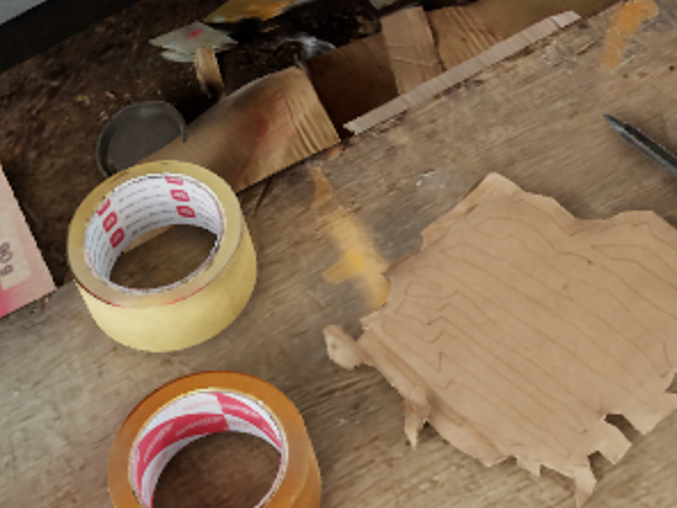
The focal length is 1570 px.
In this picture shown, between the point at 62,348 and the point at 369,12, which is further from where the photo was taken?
the point at 369,12

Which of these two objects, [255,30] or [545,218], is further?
[255,30]

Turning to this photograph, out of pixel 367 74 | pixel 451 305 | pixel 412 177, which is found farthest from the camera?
pixel 367 74

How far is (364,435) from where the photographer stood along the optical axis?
0.83m

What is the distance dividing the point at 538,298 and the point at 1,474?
308 millimetres

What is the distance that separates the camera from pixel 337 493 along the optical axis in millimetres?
814

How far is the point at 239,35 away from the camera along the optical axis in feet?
4.53

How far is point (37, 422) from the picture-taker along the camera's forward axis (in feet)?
2.83

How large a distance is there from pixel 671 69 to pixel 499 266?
6.74 inches

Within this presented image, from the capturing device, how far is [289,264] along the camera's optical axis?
90.0 cm

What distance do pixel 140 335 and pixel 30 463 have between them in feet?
0.30

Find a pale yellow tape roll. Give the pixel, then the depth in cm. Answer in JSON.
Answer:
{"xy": [211, 207], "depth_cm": 88.9}

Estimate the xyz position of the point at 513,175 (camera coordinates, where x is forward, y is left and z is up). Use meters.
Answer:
(0.914, -0.101, 0.045)

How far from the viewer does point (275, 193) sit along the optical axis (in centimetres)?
93.1

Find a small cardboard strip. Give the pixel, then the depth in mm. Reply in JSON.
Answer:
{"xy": [410, 65], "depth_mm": 1331}

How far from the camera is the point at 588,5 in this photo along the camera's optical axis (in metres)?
1.35

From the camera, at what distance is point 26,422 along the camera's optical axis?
865mm

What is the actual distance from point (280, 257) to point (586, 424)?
8.05 inches

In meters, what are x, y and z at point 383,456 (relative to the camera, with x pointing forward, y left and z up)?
(0.823, -0.023, -0.106)
